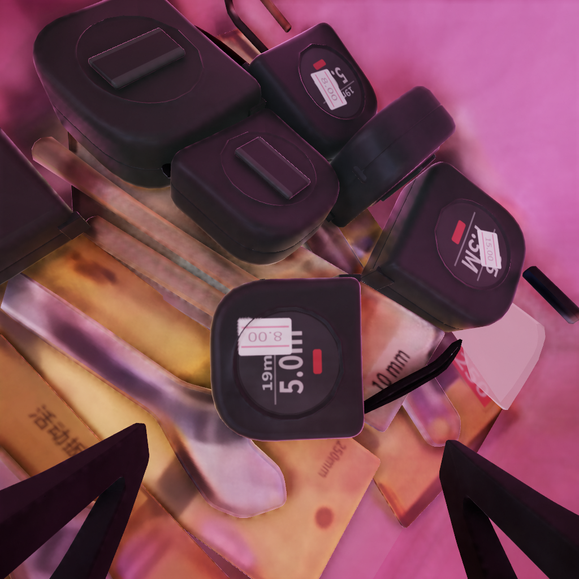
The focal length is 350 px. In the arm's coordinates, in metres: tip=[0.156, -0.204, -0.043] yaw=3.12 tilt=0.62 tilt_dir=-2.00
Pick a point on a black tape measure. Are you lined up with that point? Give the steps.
Black tape measure: at (481, 249)
Where the gripper would land, going straight down: (266, 426)
Gap right in the picture ≈ 0.119 m
Gap up in the picture ≈ 0.096 m
Picture right, in the arm's axes = (cos(yaw), sin(yaw)) = (cos(3.12), sin(3.12)) = (-1.000, 0.022)
Picture up, in the arm's axes = (-sin(yaw), cos(yaw)) = (-0.022, -1.000)
Move = gap right × picture right + gap up × picture up = 0.119 × (-1.000, 0.022) + 0.096 × (-0.022, -1.000) = (-0.121, -0.093) m
New position = tip + move = (0.156, -0.204) + (-0.121, -0.093) = (0.035, -0.297) m
Length of the move = √((-0.121)² + (-0.093)²) = 0.153 m
Lined up (within 0.02 m)? 0.153 ≥ 0.02, so no
